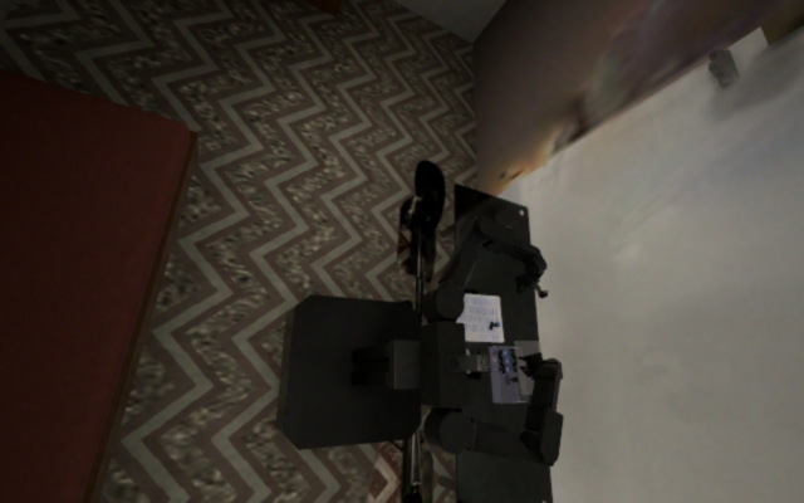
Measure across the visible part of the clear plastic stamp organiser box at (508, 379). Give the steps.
True size ≈ 24.3 cm
Edge pixels: (505, 346), (511, 403)
Size in pixels = √((511 − 505)² + (403 − 346)²) = 57 px
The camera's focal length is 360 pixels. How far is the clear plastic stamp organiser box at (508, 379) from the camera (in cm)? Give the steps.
Distance = focal length × true size / size in pixels = 360 × 24.3 / 57 = 153.5 cm
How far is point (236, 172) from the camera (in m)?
1.822
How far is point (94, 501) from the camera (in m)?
1.134
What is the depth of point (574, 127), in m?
1.887
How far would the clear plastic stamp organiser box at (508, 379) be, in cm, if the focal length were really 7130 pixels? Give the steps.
Distance = focal length × true size / size in pixels = 7130 × 24.3 / 57 = 3039.6 cm
